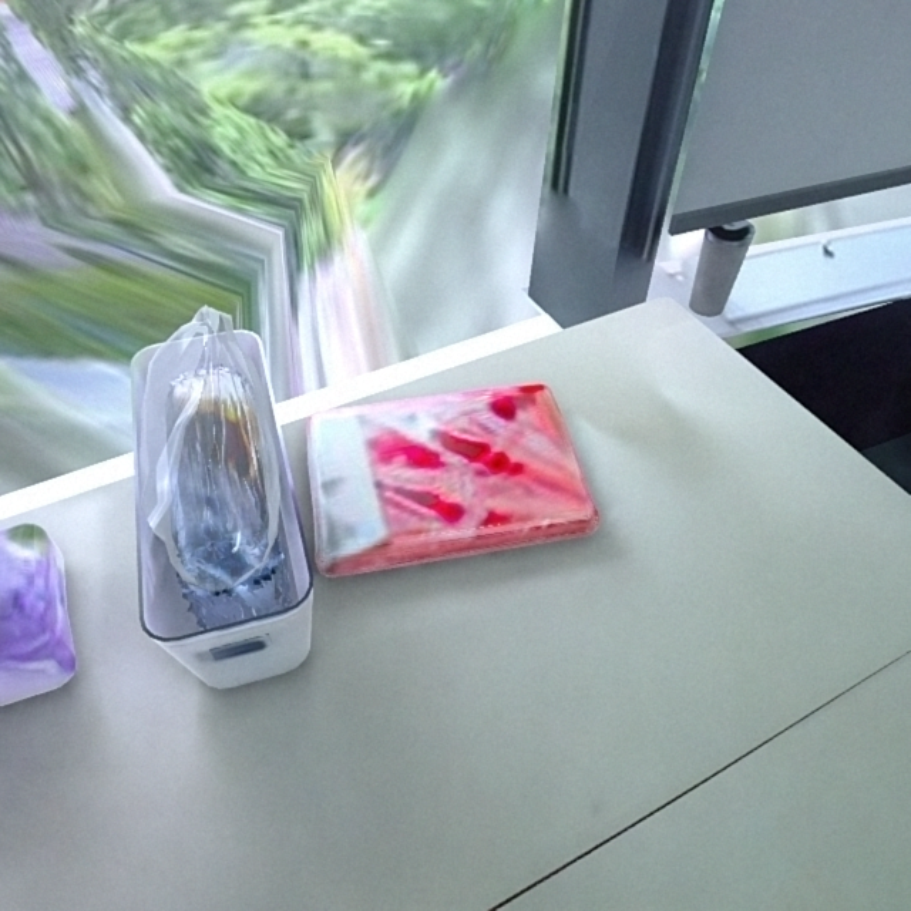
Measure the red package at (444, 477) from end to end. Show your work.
Real span ≈ 21.0 cm
Endpoints: (311, 495), (579, 460)
Span in pixels = sqrt((579 - 311)^2 + (495 - 460)^2) = 270 px
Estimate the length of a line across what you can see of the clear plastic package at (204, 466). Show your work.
Real span ≈ 8.5 cm
Endpoints: (141, 472), (277, 460)
Span in pixels = sqrt((277 - 141)^2 + (472 - 460)^2) = 137 px
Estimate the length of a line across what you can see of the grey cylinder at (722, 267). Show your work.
Real span ≈ 7.1 cm
Endpoints: (699, 258), (738, 274)
Span in pixels = sqrt((738 - 699)^2 + (274 - 258)^2) = 42 px
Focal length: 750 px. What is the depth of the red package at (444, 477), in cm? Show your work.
Distance from the camera = focal length * real span / span in pixels = 750 * 21.0 / 270 = 58.3 cm
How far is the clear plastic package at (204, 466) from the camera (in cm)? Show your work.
Distance from the camera = focal length * real span / span in pixels = 750 * 8.5 / 137 = 46.5 cm
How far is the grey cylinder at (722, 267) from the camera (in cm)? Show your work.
Distance from the camera = focal length * real span / span in pixels = 750 * 7.1 / 42 = 126.8 cm
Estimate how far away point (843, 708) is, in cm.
48.7
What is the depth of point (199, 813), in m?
0.439
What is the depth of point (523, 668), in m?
0.503
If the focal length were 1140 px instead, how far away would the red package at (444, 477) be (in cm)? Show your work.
Distance from the camera = focal length * real span / span in pixels = 1140 * 21.0 / 270 = 88.7 cm
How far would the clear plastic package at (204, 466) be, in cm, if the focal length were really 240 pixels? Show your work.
Distance from the camera = focal length * real span / span in pixels = 240 * 8.5 / 137 = 14.9 cm
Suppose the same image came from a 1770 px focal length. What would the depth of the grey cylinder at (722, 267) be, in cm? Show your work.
Distance from the camera = focal length * real span / span in pixels = 1770 * 7.1 / 42 = 299.2 cm
